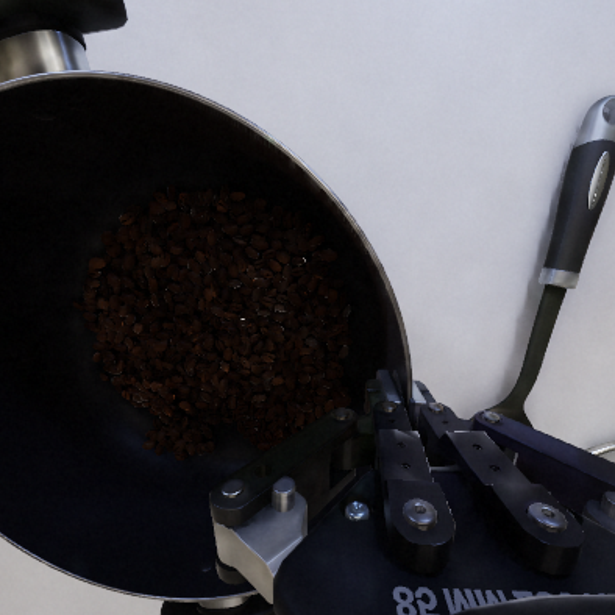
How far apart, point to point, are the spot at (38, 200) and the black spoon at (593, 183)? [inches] It comes to 13.5 in.
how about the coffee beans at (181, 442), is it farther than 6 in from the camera Yes
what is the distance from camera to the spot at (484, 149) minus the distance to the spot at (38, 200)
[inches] It's 1.9 in farther away.
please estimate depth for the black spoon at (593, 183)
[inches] Looks like 8.7 in.
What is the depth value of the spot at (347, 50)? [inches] 9.6 in, roughly.
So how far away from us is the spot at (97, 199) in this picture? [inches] It's roughly 8.7 in from the lens.
